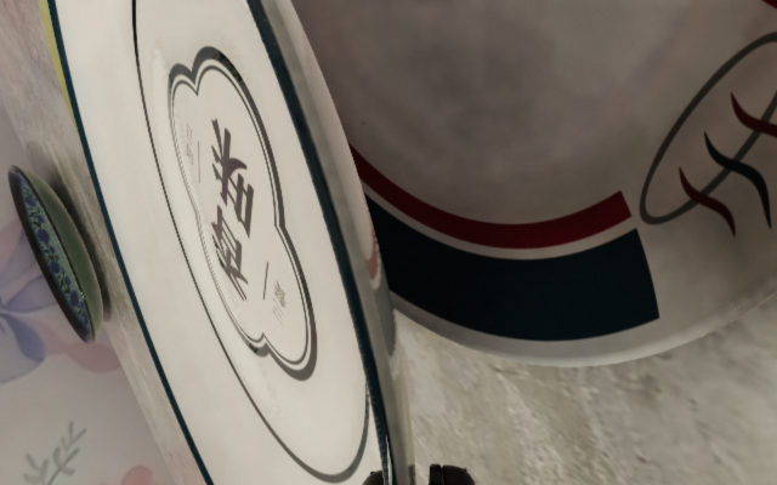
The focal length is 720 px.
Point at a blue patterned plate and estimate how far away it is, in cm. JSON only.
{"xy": [54, 256], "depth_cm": 62.1}
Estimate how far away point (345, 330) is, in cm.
11.7
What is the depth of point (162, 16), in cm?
15.5
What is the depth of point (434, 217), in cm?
16.4
